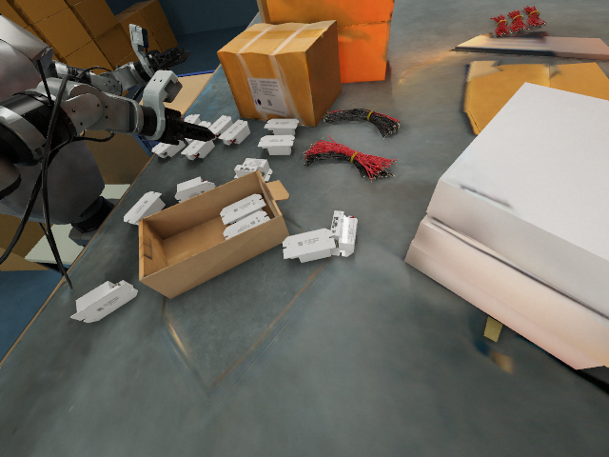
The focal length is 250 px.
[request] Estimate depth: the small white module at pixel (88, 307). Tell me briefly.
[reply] Estimated at 14.7 inches.
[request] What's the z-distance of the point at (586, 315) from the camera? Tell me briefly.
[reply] The camera is 8.3 inches from the point at (586, 315).
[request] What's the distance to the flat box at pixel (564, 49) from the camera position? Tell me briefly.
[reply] Looks like 24.6 inches.
